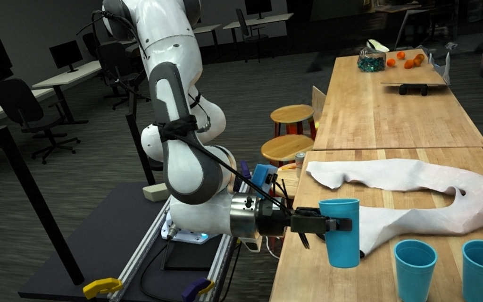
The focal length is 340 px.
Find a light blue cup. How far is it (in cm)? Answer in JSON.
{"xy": [338, 246], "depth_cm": 60.5}
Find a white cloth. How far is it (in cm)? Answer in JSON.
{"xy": [376, 228], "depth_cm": 85.3}
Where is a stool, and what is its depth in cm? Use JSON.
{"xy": [290, 118], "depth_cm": 251.6}
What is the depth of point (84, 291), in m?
0.86
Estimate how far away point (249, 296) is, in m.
2.02
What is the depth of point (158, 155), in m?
0.89
